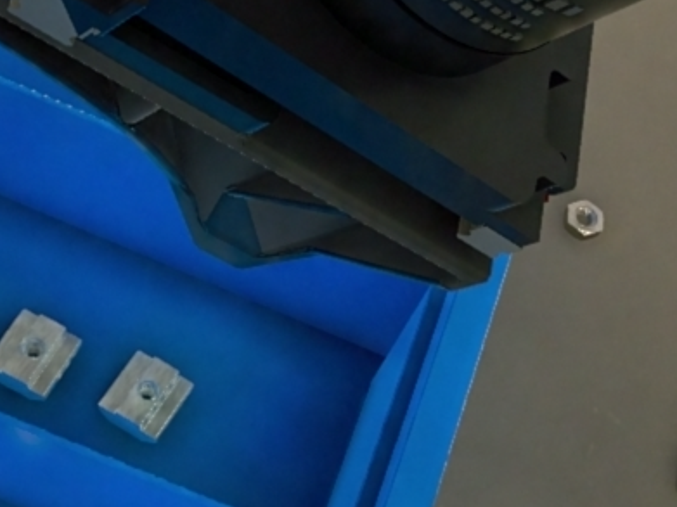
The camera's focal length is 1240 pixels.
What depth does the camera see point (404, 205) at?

~0.199 m

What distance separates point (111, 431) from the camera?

~0.348 m

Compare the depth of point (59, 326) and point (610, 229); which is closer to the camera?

point (59, 326)

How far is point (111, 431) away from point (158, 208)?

~0.063 m

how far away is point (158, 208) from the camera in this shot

~0.351 m

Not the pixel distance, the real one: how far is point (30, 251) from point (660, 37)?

~0.253 m

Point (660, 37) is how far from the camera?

~0.474 m

